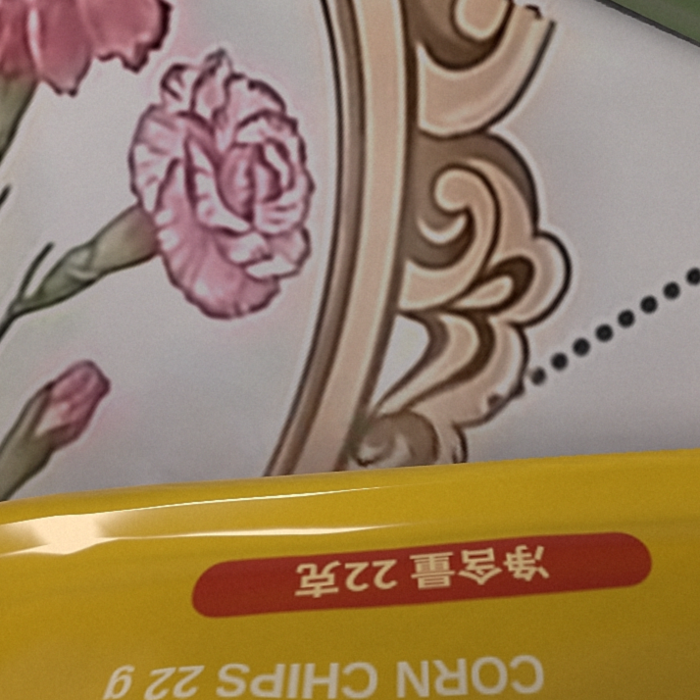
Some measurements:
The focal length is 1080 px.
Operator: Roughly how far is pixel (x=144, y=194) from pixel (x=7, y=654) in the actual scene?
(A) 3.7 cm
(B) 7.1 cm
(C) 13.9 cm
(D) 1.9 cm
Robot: C
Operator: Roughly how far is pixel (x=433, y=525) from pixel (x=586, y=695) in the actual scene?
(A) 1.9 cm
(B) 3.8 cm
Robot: A
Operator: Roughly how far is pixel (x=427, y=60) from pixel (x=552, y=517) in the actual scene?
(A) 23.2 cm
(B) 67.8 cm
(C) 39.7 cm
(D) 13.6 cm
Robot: D
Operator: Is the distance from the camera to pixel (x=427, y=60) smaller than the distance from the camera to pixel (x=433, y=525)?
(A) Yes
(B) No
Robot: B
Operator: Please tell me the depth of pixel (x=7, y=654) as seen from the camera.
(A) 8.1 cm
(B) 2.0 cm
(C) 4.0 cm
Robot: A
